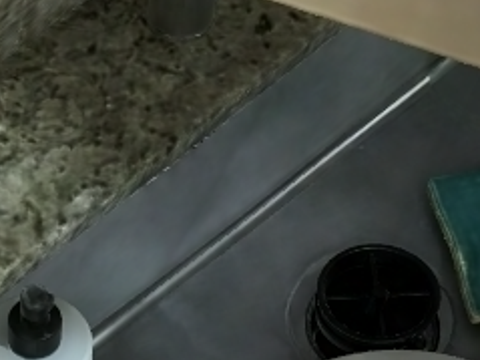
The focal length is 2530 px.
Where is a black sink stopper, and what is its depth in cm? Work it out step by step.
Position in the image: (378, 308)
Opposite edges: (313, 302), (441, 291)
Span in pixels = sqrt((441 - 313)^2 + (302 - 291)^2) = 128 px
True span: about 8.6 cm
Depth = focal length * true span / span in pixels = 2530 * 8.6 / 128 = 170.0 cm
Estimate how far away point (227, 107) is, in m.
1.62
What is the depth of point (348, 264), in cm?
171.7
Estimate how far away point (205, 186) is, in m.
1.68
